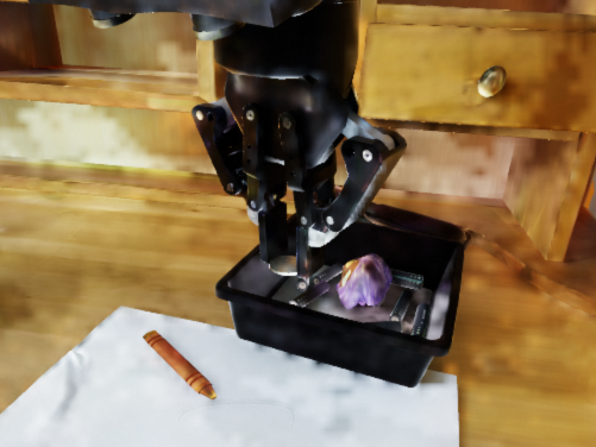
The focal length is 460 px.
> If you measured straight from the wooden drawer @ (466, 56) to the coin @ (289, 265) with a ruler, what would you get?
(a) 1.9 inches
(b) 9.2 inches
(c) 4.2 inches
b
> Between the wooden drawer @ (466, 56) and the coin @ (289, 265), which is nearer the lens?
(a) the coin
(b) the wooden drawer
a
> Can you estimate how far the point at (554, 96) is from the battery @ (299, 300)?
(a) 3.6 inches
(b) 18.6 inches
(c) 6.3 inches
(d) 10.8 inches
d
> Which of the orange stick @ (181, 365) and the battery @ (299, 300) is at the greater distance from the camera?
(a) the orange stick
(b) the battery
b
